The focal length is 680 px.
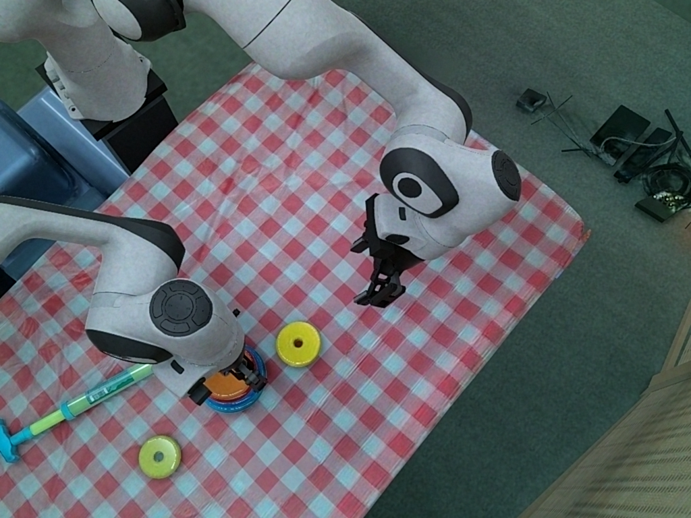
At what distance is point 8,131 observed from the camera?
4.256 ft

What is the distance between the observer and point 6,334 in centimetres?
119.4

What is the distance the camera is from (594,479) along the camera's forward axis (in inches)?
57.98

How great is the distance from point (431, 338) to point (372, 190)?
0.29 metres

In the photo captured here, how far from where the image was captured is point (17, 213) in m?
0.77

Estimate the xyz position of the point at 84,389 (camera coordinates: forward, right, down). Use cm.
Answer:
(115.7, -44.1, 22.1)

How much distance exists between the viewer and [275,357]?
1161mm

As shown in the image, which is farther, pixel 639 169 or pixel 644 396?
pixel 639 169

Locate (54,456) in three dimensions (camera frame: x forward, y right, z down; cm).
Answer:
(112.2, -47.7, 32.5)

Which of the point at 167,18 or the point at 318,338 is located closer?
the point at 167,18

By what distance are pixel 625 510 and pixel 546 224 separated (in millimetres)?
507

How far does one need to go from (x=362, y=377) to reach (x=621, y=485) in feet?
1.83

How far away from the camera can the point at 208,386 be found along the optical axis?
109.5 centimetres

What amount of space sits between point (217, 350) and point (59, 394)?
453mm

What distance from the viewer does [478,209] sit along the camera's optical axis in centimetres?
87.0

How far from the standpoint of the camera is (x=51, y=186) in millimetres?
1367

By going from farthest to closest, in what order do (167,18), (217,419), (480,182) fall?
(217,419)
(480,182)
(167,18)

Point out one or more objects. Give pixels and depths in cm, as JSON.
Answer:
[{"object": "long green toy", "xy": [125, 376], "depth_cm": 113.1}, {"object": "yellow green disc", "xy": [161, 469], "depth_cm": 109.3}, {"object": "small dark box", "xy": [529, 97], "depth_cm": 212.0}]
